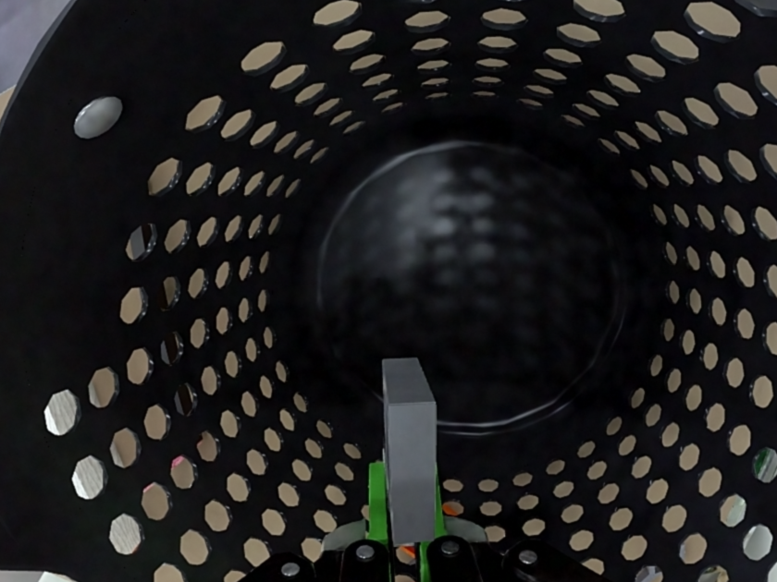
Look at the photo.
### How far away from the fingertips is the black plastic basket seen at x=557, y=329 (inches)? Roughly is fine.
I'd put it at 6 inches.

